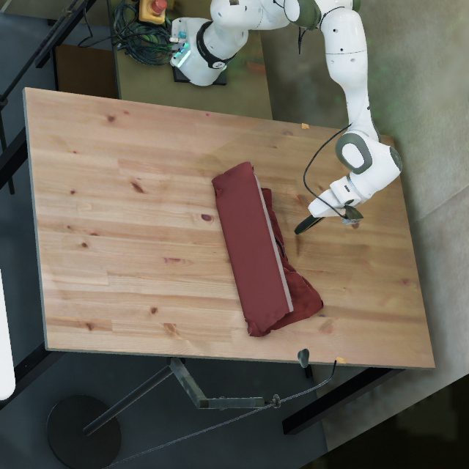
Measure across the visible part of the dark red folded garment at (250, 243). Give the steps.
Real span ≈ 45.4 cm
Endpoints: (219, 175), (288, 324)
Span in the image = √((288 - 219)² + (324 - 175)²) = 164 px
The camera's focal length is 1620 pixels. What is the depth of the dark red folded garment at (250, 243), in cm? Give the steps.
Distance = focal length · real span / span in the image = 1620 · 45.4 / 164 = 448.5 cm
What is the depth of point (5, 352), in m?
3.95
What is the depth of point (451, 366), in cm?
464.0
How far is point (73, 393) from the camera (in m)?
4.86
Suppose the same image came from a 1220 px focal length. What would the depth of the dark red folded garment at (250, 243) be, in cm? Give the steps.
Distance = focal length · real span / span in the image = 1220 · 45.4 / 164 = 337.7 cm
